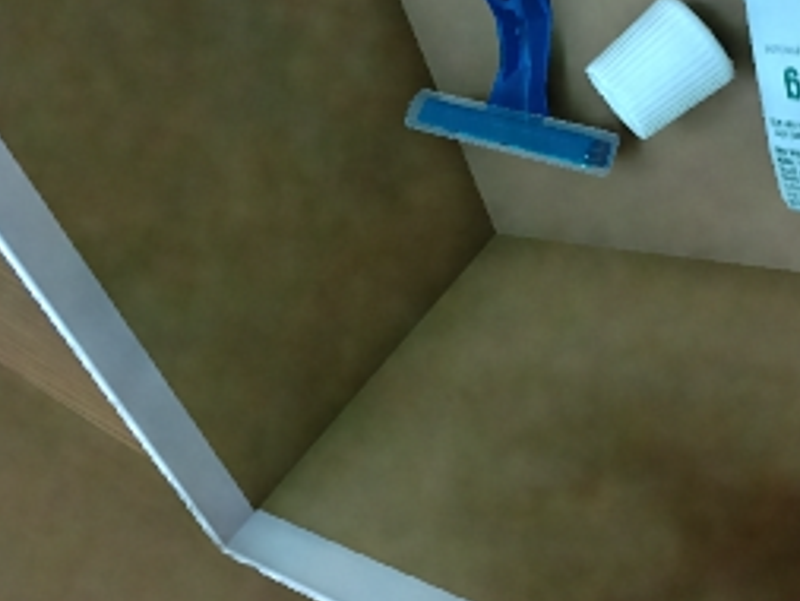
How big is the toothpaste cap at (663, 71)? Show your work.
Real span: about 1.7 cm
Edge pixels: (627, 28), (692, 106)
Span in the image = sqrt((692 - 627)^2 + (106 - 28)^2) = 102 px
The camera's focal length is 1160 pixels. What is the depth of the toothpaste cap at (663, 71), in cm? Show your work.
Distance from the camera = focal length * real span / span in the image = 1160 * 1.7 / 102 = 19.3 cm
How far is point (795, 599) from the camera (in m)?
0.173
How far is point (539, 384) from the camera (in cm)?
23.0
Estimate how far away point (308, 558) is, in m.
0.224
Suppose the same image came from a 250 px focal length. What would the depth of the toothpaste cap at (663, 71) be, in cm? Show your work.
Distance from the camera = focal length * real span / span in the image = 250 * 1.7 / 102 = 4.2 cm
